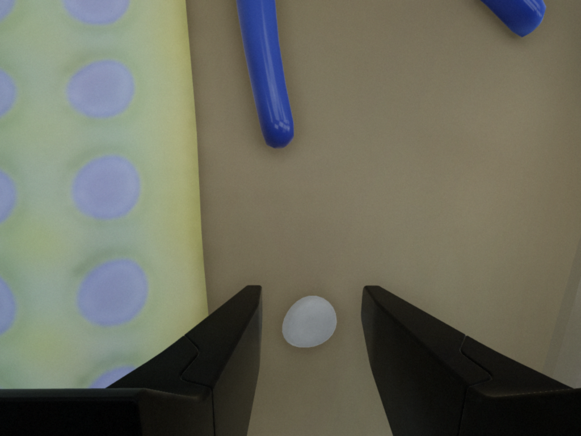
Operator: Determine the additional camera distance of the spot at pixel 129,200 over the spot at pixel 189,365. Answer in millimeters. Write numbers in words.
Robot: Fifty-one millimetres
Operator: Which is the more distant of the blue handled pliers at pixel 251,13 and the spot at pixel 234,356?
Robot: The blue handled pliers at pixel 251,13
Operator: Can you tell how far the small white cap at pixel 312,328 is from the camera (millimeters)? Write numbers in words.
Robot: One hundred fourteen millimetres
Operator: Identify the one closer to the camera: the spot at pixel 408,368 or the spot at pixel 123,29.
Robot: The spot at pixel 408,368
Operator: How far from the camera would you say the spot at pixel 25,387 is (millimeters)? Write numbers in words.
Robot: One hundred six millimetres
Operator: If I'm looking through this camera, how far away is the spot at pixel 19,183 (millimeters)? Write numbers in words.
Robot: One hundred twelve millimetres
